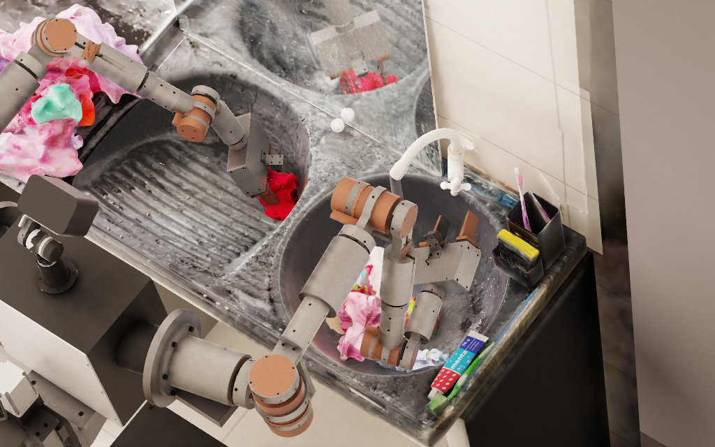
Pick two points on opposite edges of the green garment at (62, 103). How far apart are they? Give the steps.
Real span ≈ 9.6 cm
Opposite edges: (34, 105), (80, 102)
Apparent span = sqrt((80 - 34)^2 + (105 - 102)^2) = 46 px
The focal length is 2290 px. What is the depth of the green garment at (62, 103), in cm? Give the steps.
Distance from the camera = focal length * real span / apparent span = 2290 * 9.6 / 46 = 477.9 cm
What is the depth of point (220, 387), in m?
3.892
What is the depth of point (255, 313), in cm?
437.7
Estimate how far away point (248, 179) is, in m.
4.500
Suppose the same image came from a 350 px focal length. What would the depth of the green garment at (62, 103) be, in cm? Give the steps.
Distance from the camera = focal length * real span / apparent span = 350 * 9.6 / 46 = 73.0 cm
